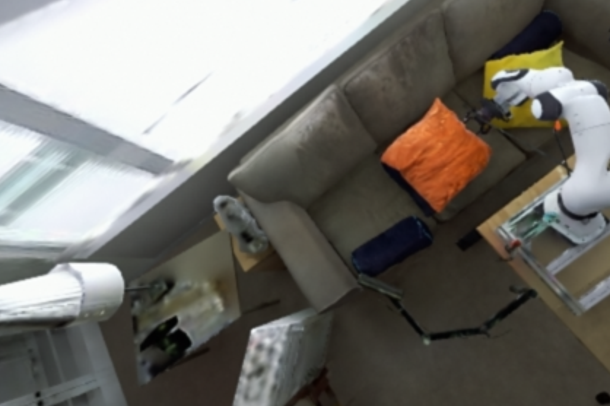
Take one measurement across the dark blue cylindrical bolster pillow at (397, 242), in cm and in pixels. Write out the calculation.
Real span: about 42.4 cm
Edges: (354, 267), (427, 226)
Span in pixels = sqrt((427 - 354)^2 + (267 - 226)^2) = 84 px
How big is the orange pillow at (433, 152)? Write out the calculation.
Real span: about 37.4 cm
Edges: (409, 128), (466, 184)
Span in pixels = sqrt((466 - 409)^2 + (184 - 128)^2) = 80 px
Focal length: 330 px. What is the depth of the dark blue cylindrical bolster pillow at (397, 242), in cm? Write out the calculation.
Distance = focal length * real span / span in pixels = 330 * 42.4 / 84 = 166.6 cm
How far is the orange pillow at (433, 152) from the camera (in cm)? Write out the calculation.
Distance = focal length * real span / span in pixels = 330 * 37.4 / 80 = 154.3 cm
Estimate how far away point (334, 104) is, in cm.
160.5
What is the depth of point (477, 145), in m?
1.486
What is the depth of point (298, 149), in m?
1.631
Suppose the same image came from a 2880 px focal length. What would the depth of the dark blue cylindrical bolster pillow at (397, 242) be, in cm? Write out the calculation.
Distance = focal length * real span / span in pixels = 2880 * 42.4 / 84 = 1453.7 cm
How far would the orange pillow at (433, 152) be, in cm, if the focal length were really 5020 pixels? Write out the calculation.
Distance = focal length * real span / span in pixels = 5020 * 37.4 / 80 = 2346.8 cm
